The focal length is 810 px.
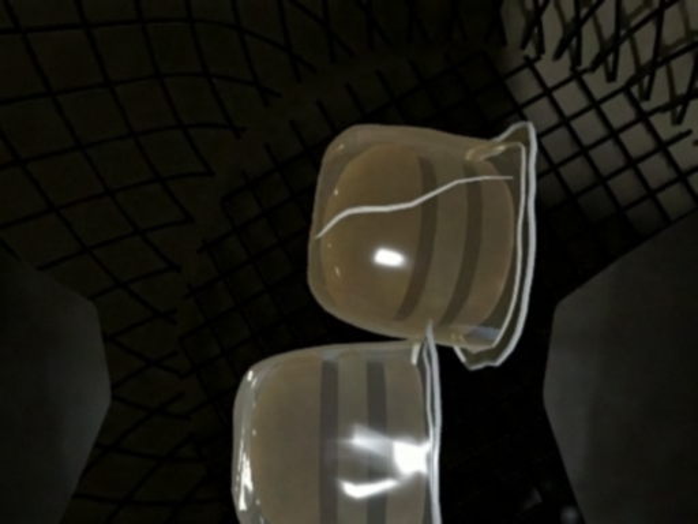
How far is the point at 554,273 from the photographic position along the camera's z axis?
0.461ft

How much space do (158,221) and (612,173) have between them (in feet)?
0.265

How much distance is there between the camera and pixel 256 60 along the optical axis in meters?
0.149

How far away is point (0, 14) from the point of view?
0.154 meters

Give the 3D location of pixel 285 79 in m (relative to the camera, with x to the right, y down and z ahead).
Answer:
(-0.012, -0.033, 0.148)

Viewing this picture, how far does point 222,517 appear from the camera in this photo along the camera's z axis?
137 mm

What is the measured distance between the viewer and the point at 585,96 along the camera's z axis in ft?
0.470

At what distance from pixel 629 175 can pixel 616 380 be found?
89mm

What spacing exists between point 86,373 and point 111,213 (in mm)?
78

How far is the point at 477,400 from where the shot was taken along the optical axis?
0.139 m

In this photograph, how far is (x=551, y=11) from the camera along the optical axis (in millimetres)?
145

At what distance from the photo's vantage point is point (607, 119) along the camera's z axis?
0.141 metres

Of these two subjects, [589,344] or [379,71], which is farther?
[379,71]

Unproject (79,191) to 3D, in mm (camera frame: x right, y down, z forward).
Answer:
(-50, -13, 149)

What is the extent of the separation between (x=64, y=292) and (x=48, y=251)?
0.278 feet

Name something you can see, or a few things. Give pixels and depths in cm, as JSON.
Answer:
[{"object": "wrapped food", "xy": [387, 269], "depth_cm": 11.1}, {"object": "black wire basket", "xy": [571, 197], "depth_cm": 13.9}]

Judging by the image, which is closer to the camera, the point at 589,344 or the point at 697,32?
the point at 589,344
